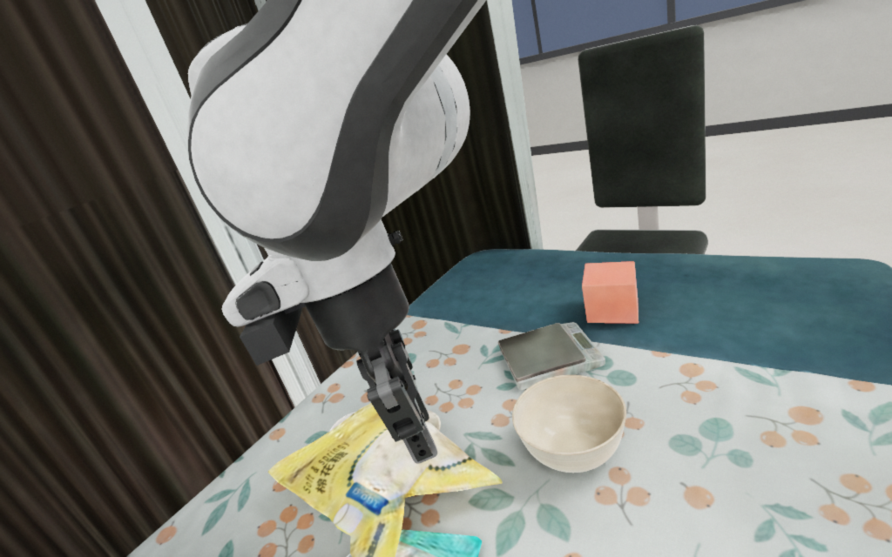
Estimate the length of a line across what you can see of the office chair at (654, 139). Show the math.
Actual size ≈ 33.3 cm
Endpoints: (587, 139), (705, 139)
Size in pixels = 705 - 587 = 118 px
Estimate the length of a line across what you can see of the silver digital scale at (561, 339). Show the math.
Actual size ≈ 12.6 cm
Endpoints: (507, 366), (591, 341)
Size in pixels = √((591 - 507)² + (366 - 341)²) = 88 px
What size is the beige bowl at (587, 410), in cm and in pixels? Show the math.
Actual size ≈ 11.5 cm
Endpoints: (513, 423), (624, 423)
Size in pixels = 624 - 513 = 111 px
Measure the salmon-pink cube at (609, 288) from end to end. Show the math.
Actual size ≈ 9.4 cm
Endpoints: (608, 262), (611, 322)
Size in pixels = √((611 - 608)² + (322 - 262)²) = 60 px
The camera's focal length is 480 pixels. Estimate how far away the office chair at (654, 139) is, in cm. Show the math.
Distance from the camera = focal length · actual size / size in pixels = 480 · 33.3 / 118 = 135.5 cm
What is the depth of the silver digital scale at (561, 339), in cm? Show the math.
Distance from the camera = focal length · actual size / size in pixels = 480 · 12.6 / 88 = 68.7 cm
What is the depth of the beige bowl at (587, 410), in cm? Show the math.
Distance from the camera = focal length · actual size / size in pixels = 480 · 11.5 / 111 = 49.7 cm
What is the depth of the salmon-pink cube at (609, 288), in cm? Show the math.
Distance from the camera = focal length · actual size / size in pixels = 480 · 9.4 / 60 = 75.2 cm
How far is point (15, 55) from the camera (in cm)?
58.5
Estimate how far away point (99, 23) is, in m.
0.646
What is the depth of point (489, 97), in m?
0.932
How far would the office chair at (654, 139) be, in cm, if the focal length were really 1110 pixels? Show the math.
Distance from the camera = focal length · actual size / size in pixels = 1110 · 33.3 / 118 = 313.2 cm
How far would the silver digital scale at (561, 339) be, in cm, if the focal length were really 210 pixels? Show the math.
Distance from the camera = focal length · actual size / size in pixels = 210 · 12.6 / 88 = 30.1 cm
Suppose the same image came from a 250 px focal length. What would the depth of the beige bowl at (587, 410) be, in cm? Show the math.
Distance from the camera = focal length · actual size / size in pixels = 250 · 11.5 / 111 = 25.9 cm
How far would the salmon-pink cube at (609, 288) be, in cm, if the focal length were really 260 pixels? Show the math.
Distance from the camera = focal length · actual size / size in pixels = 260 · 9.4 / 60 = 40.7 cm
